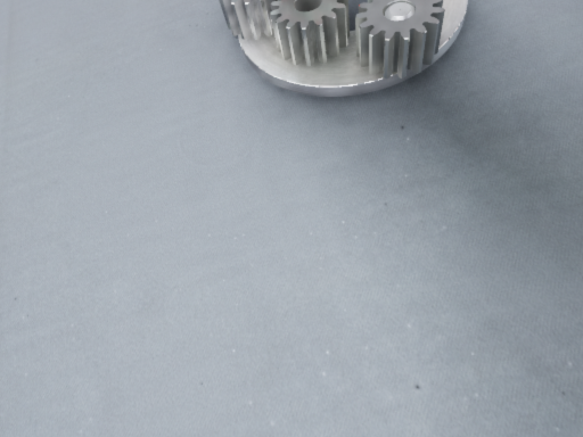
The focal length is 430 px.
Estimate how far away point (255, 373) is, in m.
0.178
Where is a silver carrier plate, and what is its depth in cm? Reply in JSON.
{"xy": [320, 80], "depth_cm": 23.8}
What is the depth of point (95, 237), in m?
0.231
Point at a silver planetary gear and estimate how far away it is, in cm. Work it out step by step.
Pixel: (308, 21)
Opposite edges: (273, 27), (348, 16)
Size in pixels = √((348 - 273)² + (27 - 16)²) = 76 px
True size ≈ 4.1 cm
Distance from the camera = focal length × true size / size in pixels = 430 × 4.1 / 76 = 23.2 cm
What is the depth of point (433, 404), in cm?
15.8
